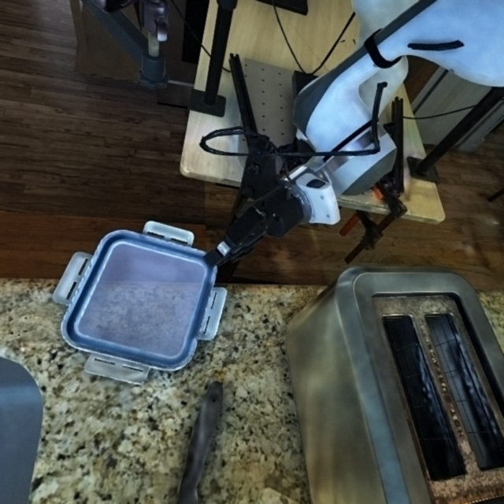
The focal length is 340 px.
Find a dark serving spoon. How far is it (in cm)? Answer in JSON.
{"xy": [205, 435], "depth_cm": 41.4}
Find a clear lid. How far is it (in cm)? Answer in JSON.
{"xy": [172, 283], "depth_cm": 49.2}
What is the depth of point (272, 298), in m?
0.55
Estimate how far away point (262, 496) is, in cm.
41.5
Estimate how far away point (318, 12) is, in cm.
125.6
